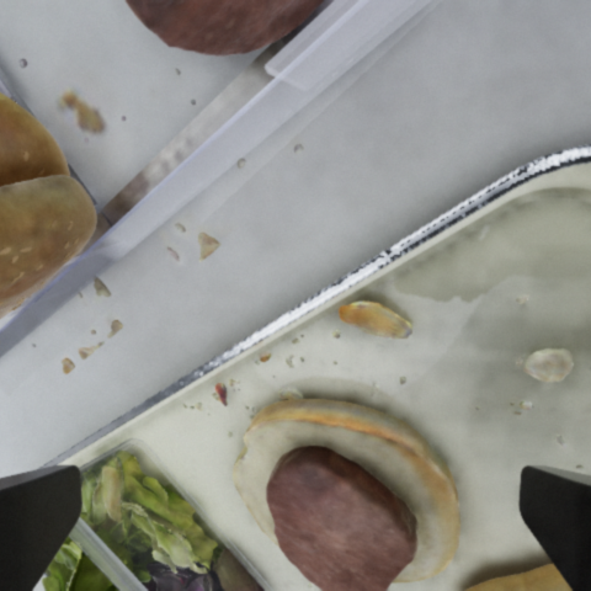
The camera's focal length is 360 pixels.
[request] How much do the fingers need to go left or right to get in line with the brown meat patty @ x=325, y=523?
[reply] 1 centimeter right
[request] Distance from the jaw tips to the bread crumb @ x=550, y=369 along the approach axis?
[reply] 4 centimeters
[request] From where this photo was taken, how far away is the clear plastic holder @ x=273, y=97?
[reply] 9 centimeters
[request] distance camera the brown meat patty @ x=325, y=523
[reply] 14 centimeters
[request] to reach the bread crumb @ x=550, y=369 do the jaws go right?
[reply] yes
